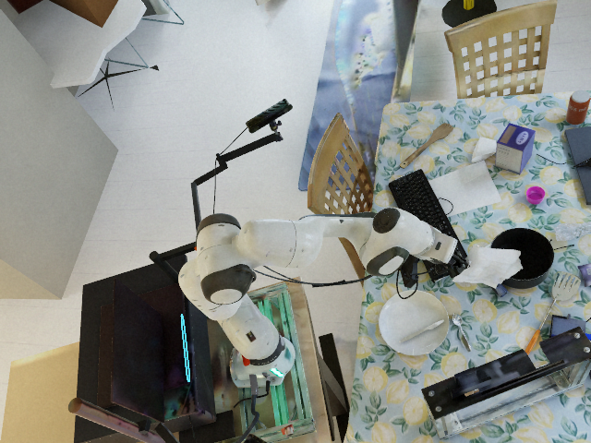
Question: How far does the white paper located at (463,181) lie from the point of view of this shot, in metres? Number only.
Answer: 1.96

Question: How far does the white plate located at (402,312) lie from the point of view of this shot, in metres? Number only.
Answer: 1.75

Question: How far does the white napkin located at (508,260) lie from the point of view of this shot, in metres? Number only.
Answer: 1.44

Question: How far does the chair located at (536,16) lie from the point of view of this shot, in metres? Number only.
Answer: 2.09

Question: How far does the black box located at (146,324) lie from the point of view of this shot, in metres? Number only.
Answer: 1.61

